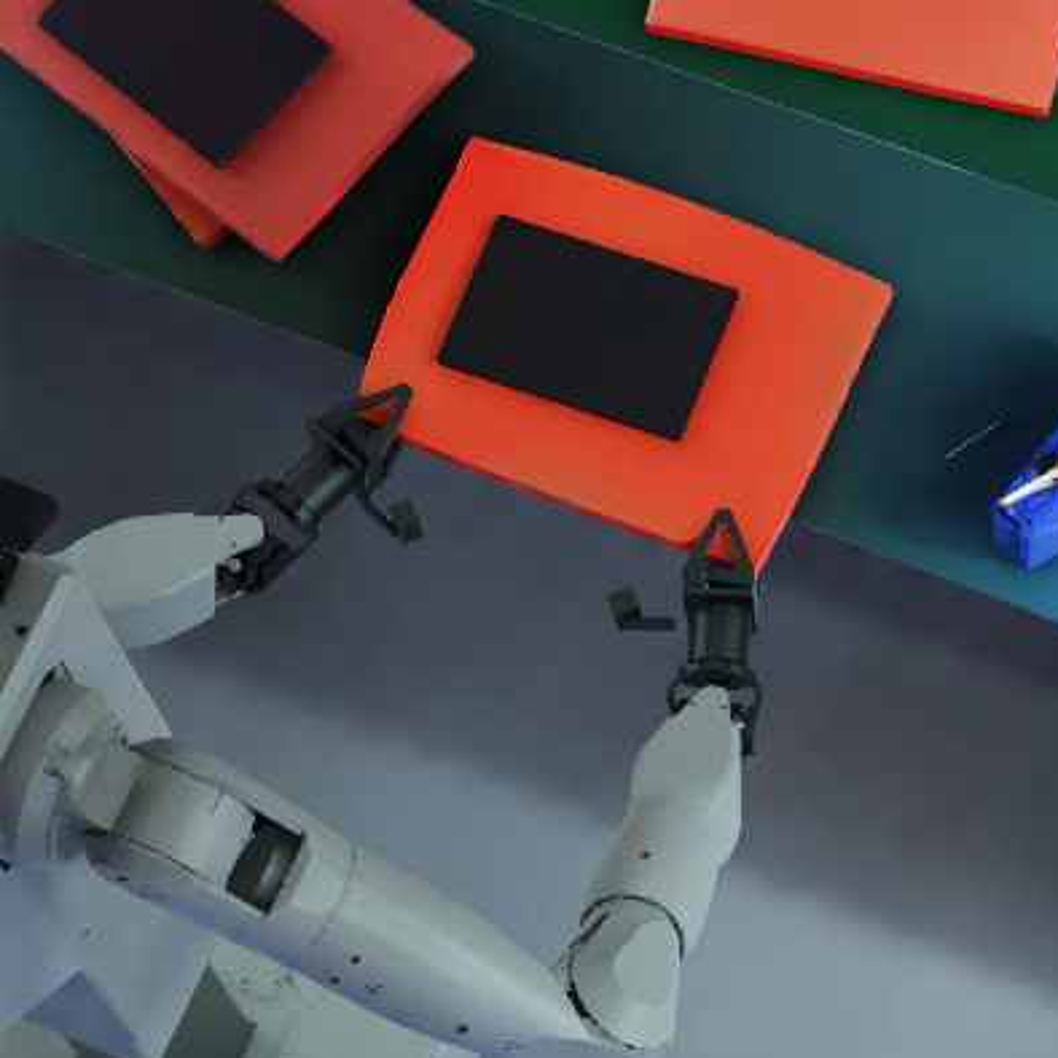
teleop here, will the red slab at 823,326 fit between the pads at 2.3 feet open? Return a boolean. True
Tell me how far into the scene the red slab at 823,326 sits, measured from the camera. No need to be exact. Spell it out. Fifteen feet
